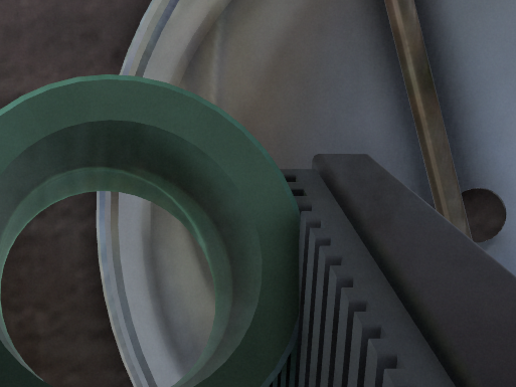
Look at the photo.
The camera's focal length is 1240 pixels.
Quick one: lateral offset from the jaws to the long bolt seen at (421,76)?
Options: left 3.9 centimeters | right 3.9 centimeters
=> right 3.9 centimeters
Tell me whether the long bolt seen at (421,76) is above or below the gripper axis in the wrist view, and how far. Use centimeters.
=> up 0.8 centimeters
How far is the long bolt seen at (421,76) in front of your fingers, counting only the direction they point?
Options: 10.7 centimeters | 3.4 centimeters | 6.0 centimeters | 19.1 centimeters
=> 6.0 centimeters
